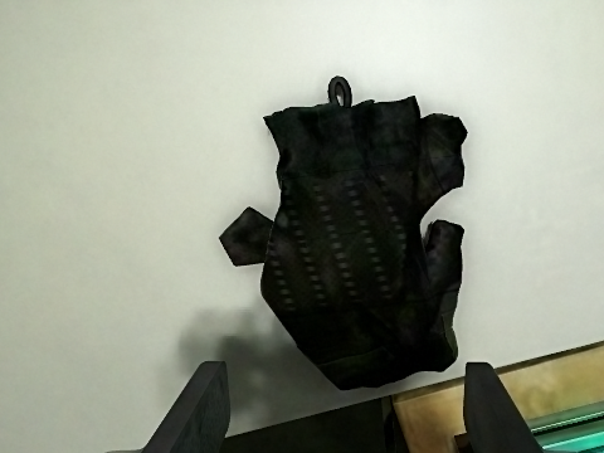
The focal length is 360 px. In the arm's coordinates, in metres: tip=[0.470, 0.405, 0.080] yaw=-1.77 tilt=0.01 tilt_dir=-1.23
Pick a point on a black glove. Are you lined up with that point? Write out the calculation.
Black glove: at (336, 219)
Spot straight below the gripper: (348, 273)
Offset right in the image ≈ -0.006 m
Offset up in the image ≈ 0.028 m
Image right, in the arm's axes = (cos(yaw), sin(yaw)) = (cos(-1.77), sin(-1.77)) = (-0.198, -0.980)
Image up, in the arm's axes = (-sin(yaw), cos(yaw)) = (0.980, -0.198)
Move = offset right · image right + offset up · image up = -0.006 · (-0.198, -0.980) + 0.028 · (0.980, -0.198) = (0.029, 0.000) m
New position = tip + move = (0.470, 0.405) + (0.029, 0.000) = (0.499, 0.405) m
Distance to move = √(0.029² + 0.000²) = 0.029 m
Lined up (within 0.02 m)? 0.029 ≥ 0.02, so no
